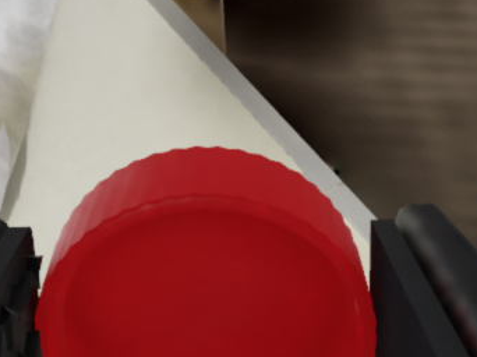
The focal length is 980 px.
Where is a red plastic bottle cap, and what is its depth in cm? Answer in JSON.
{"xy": [172, 318], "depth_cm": 9.7}
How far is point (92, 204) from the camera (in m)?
0.09
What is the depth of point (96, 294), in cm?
9.6
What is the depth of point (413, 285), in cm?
7.2
